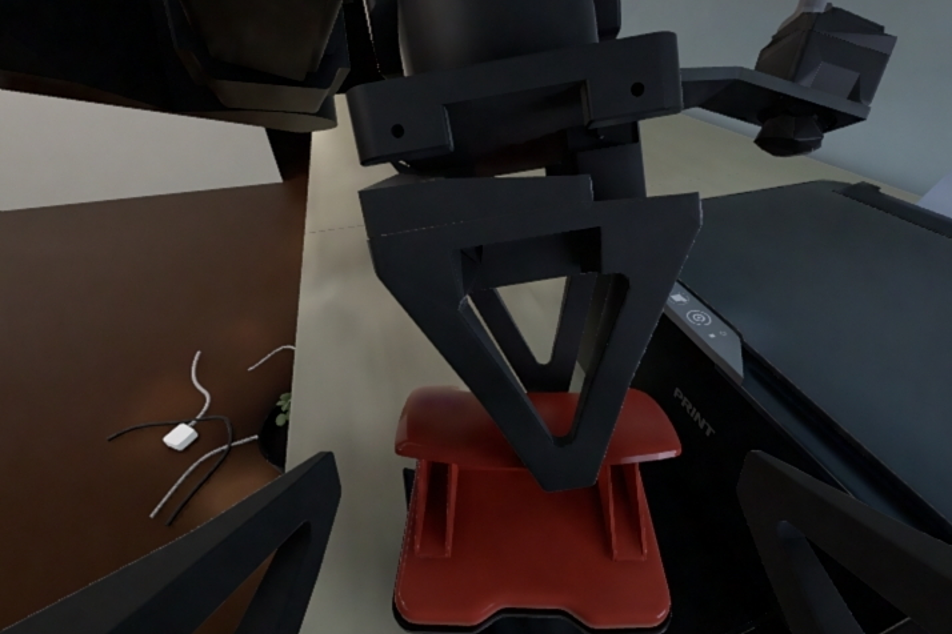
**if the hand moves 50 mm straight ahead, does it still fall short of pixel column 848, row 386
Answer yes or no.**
Yes.

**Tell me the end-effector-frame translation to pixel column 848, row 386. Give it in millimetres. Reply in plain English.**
Go 161 mm right, 41 mm down and 94 mm forward.

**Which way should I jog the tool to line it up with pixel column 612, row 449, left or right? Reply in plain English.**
The answer is right.

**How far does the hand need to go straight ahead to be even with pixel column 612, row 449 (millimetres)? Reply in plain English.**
Roughly 15 mm ahead of the tips.

